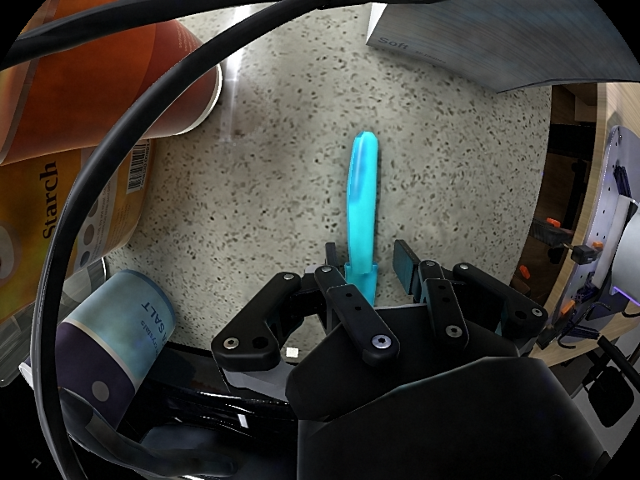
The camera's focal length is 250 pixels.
So is the cyan knife at pixel <365, 187> further from the camera than 10cm, would you say?
Answer:
yes
What depth does the camera see the spot at <272, 162> at? Roughly is fine.
Answer:
16cm
closest to cam between the spot at <329, 217> and the spot at <505, 336>?
Answer:
the spot at <505, 336>
What's the range from the camera to the spot at <143, 244>? Roughly is fine.
Answer:
18cm
Which is farther out, the spot at <409, 113> or the spot at <396, 281>?
Answer:
the spot at <396, 281>
At what distance from the camera does the spot at <389, 376> appear? Roughly is fine.
Answer:
6cm
